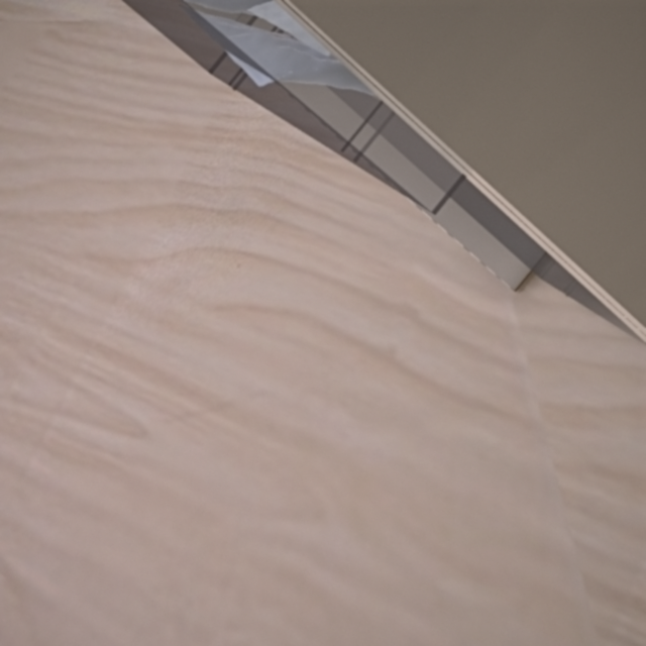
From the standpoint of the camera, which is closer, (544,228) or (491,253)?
(544,228)

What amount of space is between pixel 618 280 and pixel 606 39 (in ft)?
0.18

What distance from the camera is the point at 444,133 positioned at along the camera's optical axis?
544mm

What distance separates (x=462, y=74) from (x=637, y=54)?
43mm

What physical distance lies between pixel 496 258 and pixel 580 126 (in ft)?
0.58

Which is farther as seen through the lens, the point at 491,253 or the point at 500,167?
the point at 491,253

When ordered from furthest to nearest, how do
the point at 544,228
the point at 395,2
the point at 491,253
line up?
the point at 491,253
the point at 544,228
the point at 395,2

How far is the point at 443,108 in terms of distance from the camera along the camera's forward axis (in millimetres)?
542

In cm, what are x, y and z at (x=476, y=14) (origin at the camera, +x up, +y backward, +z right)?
(6.4, -53.8, 3.2)

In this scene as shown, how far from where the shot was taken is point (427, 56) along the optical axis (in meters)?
0.54

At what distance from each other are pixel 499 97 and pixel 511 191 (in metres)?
0.02

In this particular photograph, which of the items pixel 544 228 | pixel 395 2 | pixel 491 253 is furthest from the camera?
pixel 491 253

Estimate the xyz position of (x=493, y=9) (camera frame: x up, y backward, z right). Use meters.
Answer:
(0.065, -0.540, 0.035)

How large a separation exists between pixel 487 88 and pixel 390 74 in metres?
0.02

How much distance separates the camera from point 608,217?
570 mm

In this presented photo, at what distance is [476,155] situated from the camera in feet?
1.80

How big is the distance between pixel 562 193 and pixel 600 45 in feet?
0.11

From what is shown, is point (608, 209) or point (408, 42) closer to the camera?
point (408, 42)

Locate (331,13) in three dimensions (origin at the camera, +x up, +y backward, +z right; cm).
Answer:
(6.2, -52.3, 0.2)

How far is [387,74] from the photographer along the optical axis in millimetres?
533

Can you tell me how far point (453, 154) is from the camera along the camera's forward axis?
0.55 metres

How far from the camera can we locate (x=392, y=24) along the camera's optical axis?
20.87 inches

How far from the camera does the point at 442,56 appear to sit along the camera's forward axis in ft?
1.76
